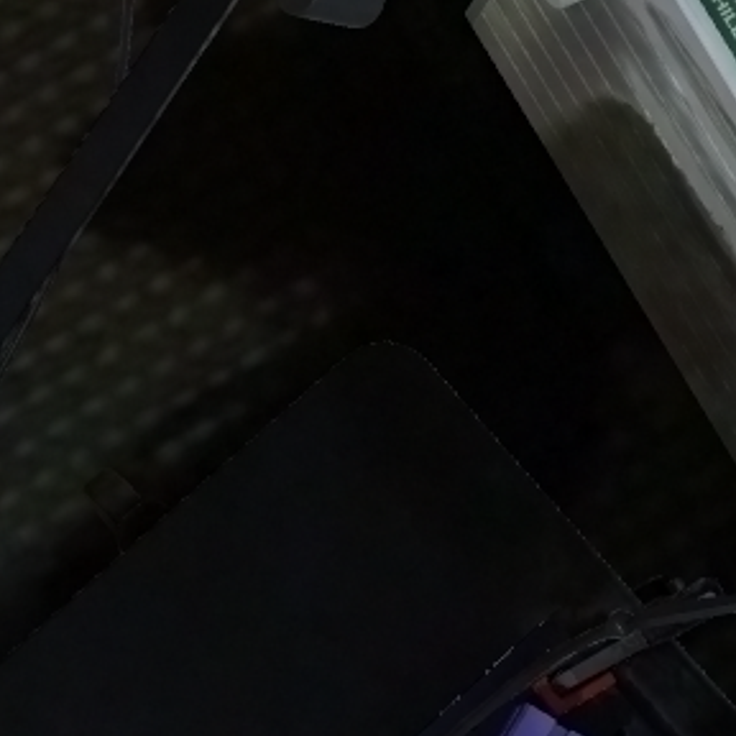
> How far away from the viewer does the point at (614, 635) sit in centimetres?
156 cm
> In the actual world, the point at (558, 80) is how far from the point at (479, 305) in centimetres?
31 cm
> What's the range from the camera to the point at (479, 305) in centimetres?
269 cm
> What is the Euclidean distance between the point at (152, 453) and the point at (614, 635) in centimetres?
112 cm
> I need to know if the point at (635, 425) is closer than 100 cm to the camera. Answer yes or no.
No
> What's the 3D distance the point at (716, 208) to the point at (635, 425) in centimetres?
47 cm
> Please tell me the depth of the point at (716, 208) as seen from the camera. [centimetres]
225 cm
